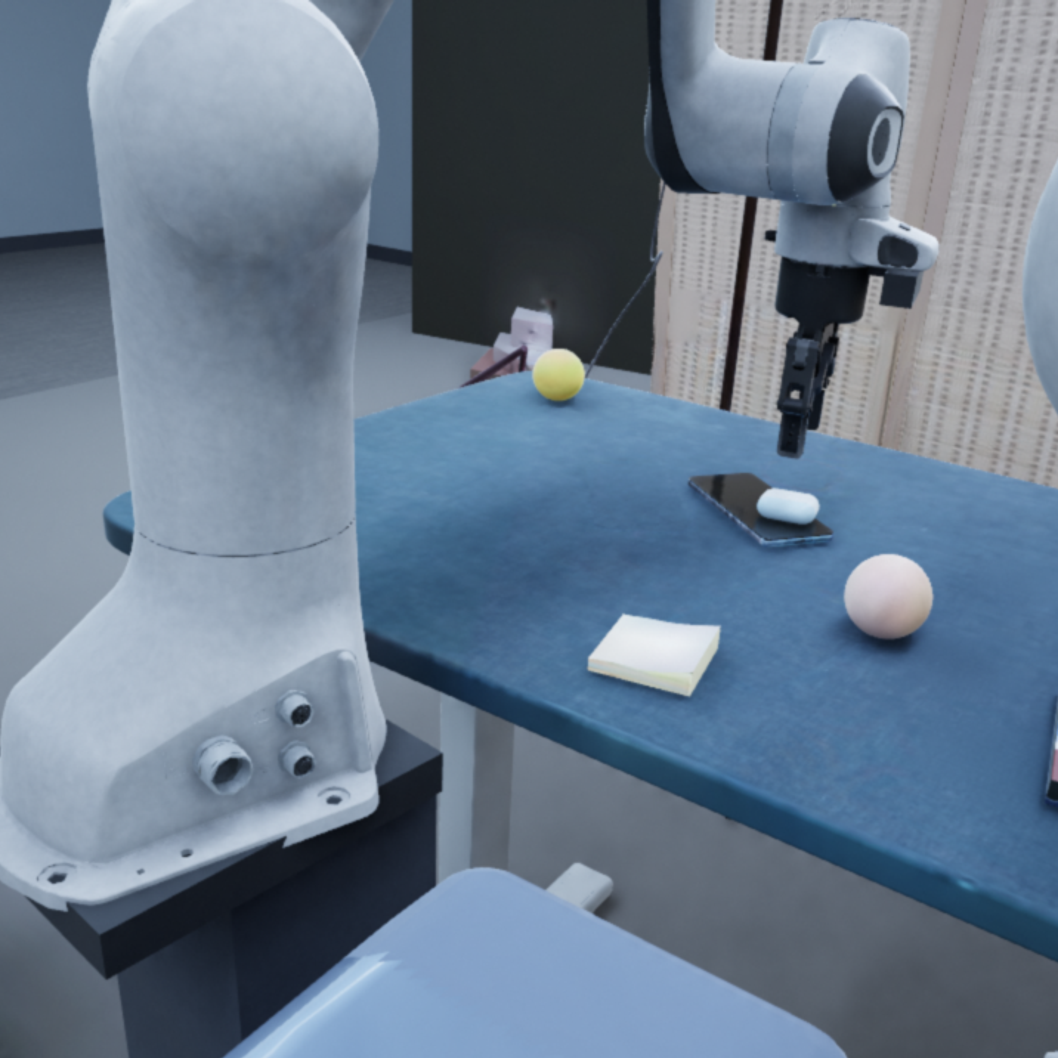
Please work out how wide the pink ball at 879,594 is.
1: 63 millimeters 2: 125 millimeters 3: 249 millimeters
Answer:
1: 63 millimeters
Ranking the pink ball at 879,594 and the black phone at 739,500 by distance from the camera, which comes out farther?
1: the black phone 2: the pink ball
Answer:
1: the black phone
